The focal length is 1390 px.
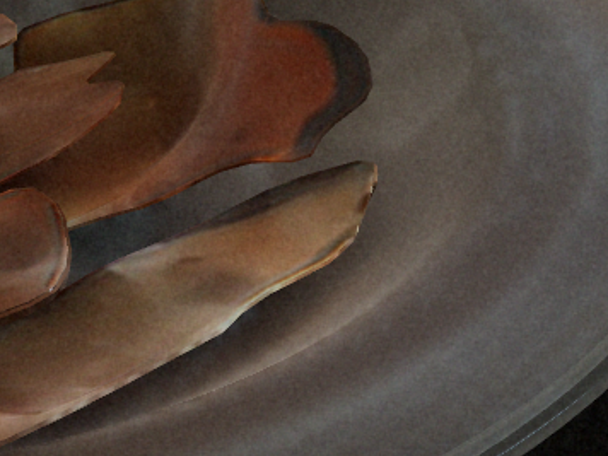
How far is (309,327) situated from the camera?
0.551 ft

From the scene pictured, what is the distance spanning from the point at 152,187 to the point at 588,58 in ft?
0.209

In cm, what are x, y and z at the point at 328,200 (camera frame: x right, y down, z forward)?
(0.3, -0.3, 17.7)

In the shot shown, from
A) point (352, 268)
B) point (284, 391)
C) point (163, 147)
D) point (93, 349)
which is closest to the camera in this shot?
point (284, 391)

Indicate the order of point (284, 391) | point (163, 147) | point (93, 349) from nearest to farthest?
1. point (284, 391)
2. point (93, 349)
3. point (163, 147)

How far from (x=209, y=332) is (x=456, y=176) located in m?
0.048

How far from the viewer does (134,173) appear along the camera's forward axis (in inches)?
8.12

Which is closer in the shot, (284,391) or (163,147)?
(284,391)

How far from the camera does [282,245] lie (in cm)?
17.0

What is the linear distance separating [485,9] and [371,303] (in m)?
0.076

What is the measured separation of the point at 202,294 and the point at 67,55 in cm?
8.1

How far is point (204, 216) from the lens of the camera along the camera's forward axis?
0.678ft

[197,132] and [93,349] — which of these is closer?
[93,349]

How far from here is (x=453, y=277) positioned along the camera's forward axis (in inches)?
5.96

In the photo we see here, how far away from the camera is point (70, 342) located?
0.156 metres

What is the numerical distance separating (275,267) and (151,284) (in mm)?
15

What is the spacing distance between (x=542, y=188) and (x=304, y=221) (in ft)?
0.096

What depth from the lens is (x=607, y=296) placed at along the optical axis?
14.4 cm

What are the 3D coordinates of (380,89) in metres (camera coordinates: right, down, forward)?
(0.012, -0.022, 0.220)

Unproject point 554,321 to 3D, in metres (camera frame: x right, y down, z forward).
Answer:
(0.025, 0.009, 0.141)

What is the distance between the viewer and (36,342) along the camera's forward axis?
0.157 m

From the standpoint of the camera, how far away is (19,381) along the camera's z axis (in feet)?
0.476
